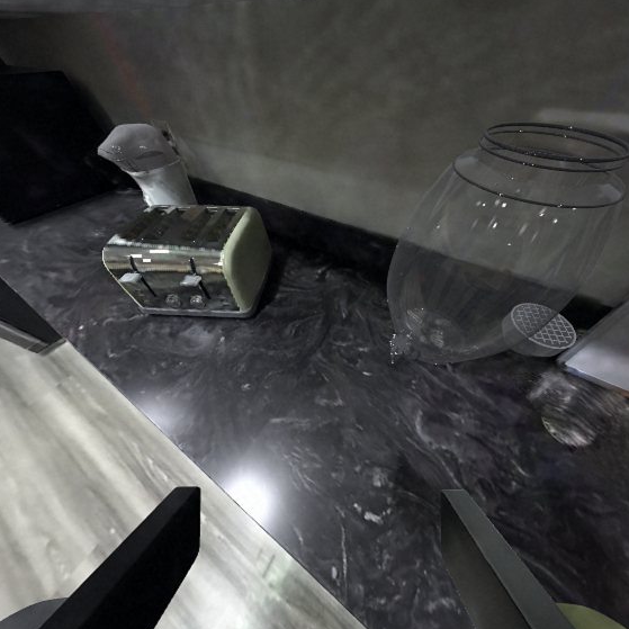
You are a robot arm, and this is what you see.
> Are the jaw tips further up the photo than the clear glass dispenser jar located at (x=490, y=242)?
nope
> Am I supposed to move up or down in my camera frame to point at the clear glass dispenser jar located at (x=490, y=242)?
up
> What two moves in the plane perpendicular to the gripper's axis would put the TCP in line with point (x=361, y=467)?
0.048 m right; 0.168 m down
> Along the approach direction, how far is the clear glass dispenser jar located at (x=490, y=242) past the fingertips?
0.138 m
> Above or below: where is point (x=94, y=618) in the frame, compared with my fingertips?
below
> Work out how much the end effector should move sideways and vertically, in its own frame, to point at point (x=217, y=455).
0.188 m left; 0.155 m down
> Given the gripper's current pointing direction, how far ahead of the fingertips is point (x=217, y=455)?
0.286 m
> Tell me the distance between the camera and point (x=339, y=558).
0.287 m
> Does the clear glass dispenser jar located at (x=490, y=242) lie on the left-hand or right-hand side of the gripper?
right
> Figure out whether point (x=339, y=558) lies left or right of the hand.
right
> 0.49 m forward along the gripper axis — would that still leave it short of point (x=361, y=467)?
nope
